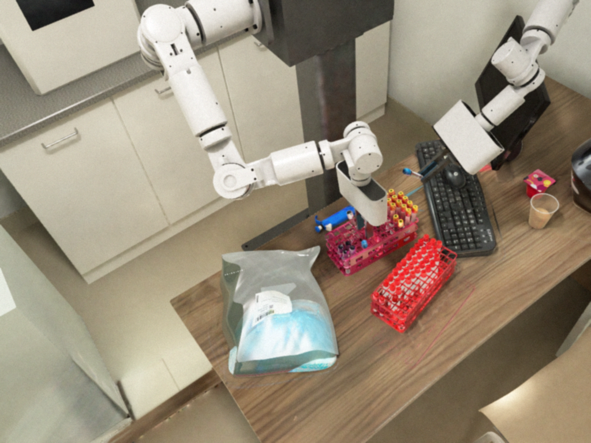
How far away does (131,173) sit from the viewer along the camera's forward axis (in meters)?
2.179

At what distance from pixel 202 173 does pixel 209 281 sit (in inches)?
40.99

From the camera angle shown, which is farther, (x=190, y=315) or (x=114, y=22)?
(x=114, y=22)

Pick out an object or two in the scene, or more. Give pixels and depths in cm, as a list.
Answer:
- red tube rack (408,317): 128.4 cm
- pink tube rack (373,241): 147.9 cm

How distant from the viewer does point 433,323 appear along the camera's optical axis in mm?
1326

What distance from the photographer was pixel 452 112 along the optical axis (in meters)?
1.244

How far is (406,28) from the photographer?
2512mm

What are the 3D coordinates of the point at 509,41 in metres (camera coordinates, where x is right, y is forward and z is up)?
(0.453, 1.118, 0.381)

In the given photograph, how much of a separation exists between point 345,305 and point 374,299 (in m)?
0.104

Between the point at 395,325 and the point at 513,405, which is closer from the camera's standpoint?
the point at 395,325

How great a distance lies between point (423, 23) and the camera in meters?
2.397

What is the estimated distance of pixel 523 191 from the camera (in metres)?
1.560

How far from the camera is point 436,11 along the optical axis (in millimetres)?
2291

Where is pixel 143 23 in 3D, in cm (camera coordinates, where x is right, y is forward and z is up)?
(-29.1, 101.1, 37.9)

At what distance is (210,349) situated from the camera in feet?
4.403

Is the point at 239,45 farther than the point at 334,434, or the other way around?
the point at 239,45

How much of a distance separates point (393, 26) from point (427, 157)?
1.198 meters

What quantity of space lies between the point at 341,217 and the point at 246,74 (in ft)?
3.178
